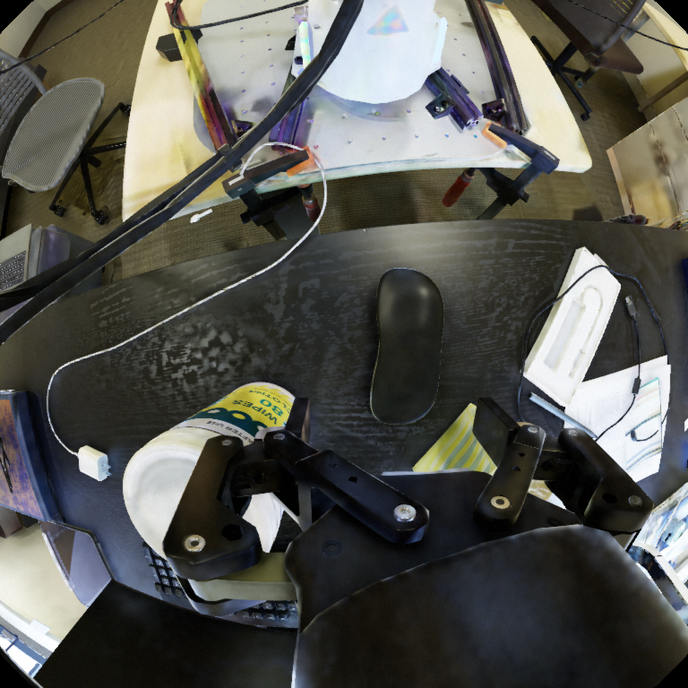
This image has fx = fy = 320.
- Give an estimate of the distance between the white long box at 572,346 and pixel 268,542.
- roughly 41.6 cm
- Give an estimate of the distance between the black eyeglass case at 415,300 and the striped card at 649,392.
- roughly 46.7 cm
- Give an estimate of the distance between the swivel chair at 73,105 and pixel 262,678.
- roughly 164.9 cm
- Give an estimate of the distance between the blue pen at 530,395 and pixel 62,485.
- roughly 77.0 cm
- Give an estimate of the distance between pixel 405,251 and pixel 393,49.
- roughly 22.9 cm
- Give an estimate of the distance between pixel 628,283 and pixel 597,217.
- roughly 112.7 cm
